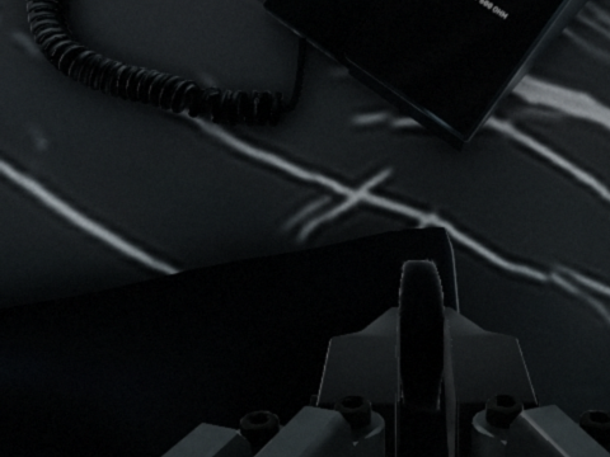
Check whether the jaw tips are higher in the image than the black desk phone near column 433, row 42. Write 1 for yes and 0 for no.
0.

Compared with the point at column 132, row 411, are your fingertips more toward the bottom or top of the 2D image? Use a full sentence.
The fingertips are closer to the top edge than the point at column 132, row 411.

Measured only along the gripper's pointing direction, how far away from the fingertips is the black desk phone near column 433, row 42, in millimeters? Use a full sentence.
Moving straight along its axis, the tool tip reaches the level of the black desk phone near column 433, row 42 after 201 mm.

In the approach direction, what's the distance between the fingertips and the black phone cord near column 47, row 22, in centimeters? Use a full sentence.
Along the gripper's pointing direction, the black phone cord near column 47, row 22 lies ahead of the fingertips by 21.1 cm.

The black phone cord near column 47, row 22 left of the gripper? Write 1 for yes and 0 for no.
1

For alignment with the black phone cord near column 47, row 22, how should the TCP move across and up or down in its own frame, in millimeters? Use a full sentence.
Aligning the claw with the black phone cord near column 47, row 22 in the gripper frame takes 169 mm to the left and 62 mm up.

